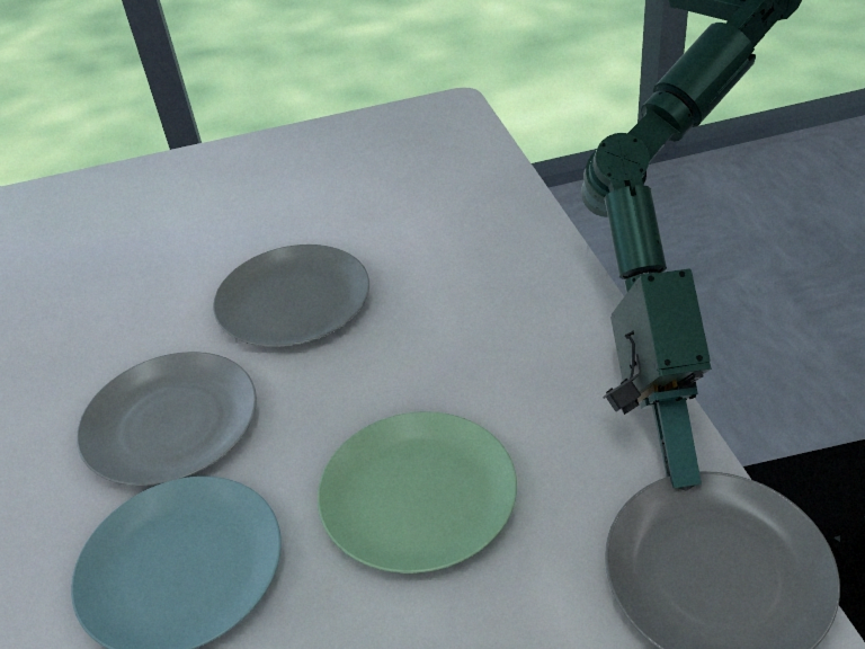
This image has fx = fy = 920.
Query: Would you say the green plate at pixel 399,479 is wider than 7 centimetres? Yes or no?
Result: yes
Query: Which is nearer to the camera, would you say: the grey plate at pixel 765,585 or the green plate at pixel 399,479?
Result: the grey plate
Query: I want to know how far the green plate at pixel 399,479 is from the grey plate at pixel 765,585. In cm, please. Roughly is fine.
Result: 33 centimetres
Query: What depth would a depth sensor at the camera report for the teal plate at pixel 183,532? In cm, please. Roughly is fine.
Result: 84 centimetres
